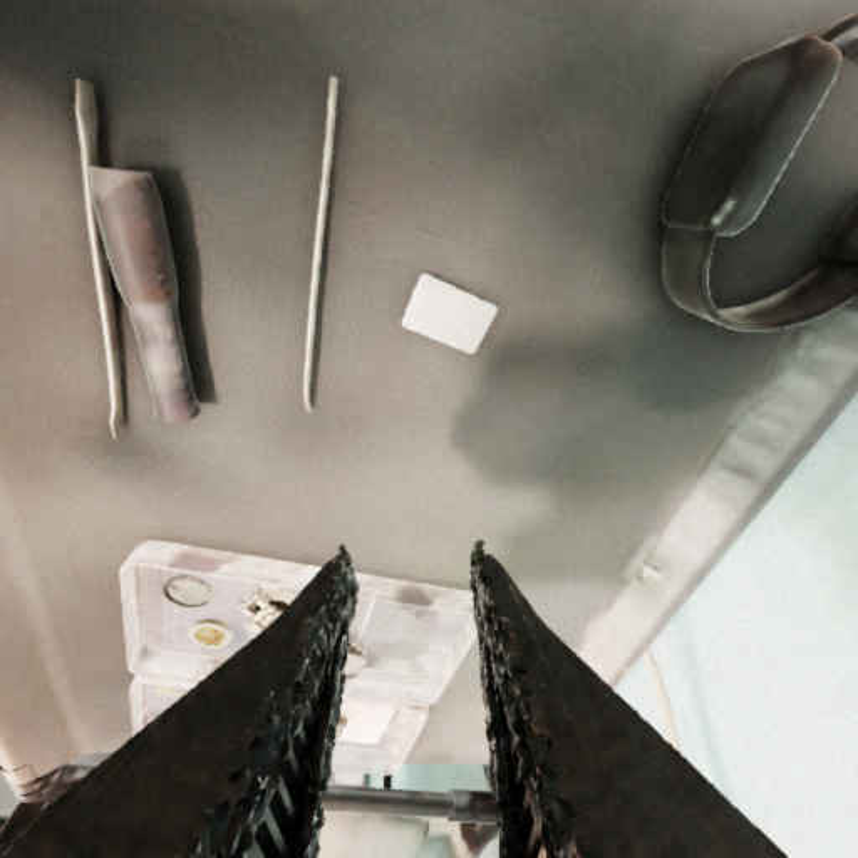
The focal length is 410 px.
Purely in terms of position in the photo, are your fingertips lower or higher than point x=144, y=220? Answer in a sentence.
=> In the photo, the fingertips appear lower than point x=144, y=220.
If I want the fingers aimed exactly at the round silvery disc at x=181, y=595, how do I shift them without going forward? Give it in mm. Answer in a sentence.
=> Move 122 mm to the left and 87 mm down to align with the round silvery disc at x=181, y=595.
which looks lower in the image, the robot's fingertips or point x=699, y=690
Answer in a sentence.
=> In the image, point x=699, y=690 appears lower than the robot's fingertips.
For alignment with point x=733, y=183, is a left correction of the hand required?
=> No.
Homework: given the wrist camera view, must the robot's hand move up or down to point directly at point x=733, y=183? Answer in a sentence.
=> Go up to aim at point x=733, y=183.
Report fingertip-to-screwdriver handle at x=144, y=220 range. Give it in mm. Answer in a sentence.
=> I'd put it at 124 mm.
